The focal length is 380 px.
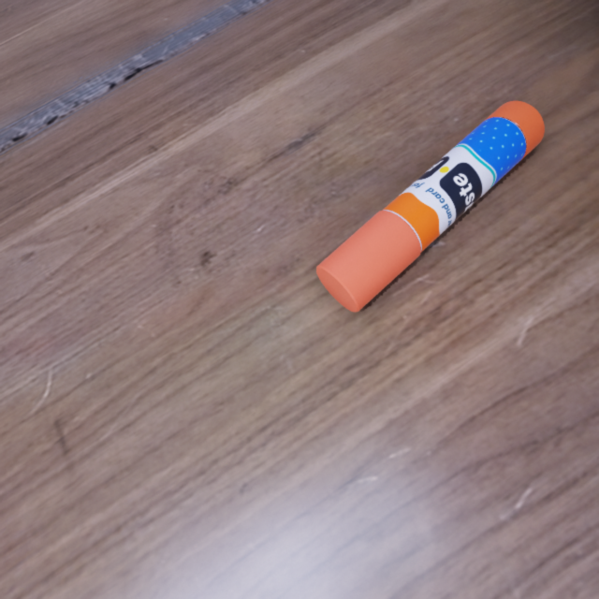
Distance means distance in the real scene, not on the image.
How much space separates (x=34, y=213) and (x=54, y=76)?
109 mm

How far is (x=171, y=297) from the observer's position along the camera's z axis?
0.579 ft

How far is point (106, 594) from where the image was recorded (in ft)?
0.45

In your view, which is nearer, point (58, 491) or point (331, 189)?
point (58, 491)

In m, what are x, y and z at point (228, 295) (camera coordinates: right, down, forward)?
(-0.032, -0.002, 0.173)

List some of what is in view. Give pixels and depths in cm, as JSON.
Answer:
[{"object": "orange cylinder", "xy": [398, 244], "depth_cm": 14.6}, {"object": "glue stick", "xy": [464, 169], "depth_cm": 15.3}]

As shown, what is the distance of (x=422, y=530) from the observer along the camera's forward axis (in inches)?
5.12

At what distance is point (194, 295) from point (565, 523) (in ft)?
0.54

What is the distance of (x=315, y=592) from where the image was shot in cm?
12.7

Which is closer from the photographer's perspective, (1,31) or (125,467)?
(125,467)

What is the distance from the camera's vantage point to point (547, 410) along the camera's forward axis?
0.454ft

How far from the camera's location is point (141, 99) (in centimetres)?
22.9

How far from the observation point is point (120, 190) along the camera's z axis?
0.20 meters

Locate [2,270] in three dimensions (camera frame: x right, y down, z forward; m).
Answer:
(-0.152, -0.015, 0.195)

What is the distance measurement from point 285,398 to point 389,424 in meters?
0.04

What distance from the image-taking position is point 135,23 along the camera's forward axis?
25.8cm

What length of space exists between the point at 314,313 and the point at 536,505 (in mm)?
104

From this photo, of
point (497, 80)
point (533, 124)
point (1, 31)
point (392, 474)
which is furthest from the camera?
point (1, 31)
